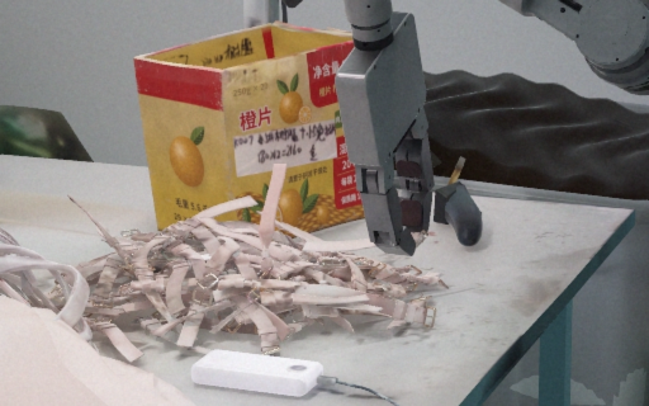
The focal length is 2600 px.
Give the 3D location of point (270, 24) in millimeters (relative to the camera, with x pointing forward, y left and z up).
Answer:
(3923, 81, 268)

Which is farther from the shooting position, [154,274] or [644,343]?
[644,343]

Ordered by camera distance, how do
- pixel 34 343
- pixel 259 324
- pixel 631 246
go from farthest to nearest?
pixel 631 246, pixel 259 324, pixel 34 343

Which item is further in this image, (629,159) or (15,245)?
(629,159)

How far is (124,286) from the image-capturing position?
334.5 cm

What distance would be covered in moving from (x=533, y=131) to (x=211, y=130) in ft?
4.056

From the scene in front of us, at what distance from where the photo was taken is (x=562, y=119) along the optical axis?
4.864 m

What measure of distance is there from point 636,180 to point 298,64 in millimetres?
988

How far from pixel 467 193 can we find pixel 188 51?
1.496ft

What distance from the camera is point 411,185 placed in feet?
10.350

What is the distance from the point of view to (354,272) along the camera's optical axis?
3.384 metres

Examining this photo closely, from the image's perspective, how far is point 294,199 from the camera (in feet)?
12.222

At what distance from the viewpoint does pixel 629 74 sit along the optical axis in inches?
111.30

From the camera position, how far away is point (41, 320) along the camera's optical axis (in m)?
3.103

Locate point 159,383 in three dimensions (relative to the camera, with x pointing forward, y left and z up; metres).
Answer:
(3.119, 0.198, -0.216)

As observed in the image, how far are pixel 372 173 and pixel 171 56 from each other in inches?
32.13

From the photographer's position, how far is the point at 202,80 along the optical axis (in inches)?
142.88
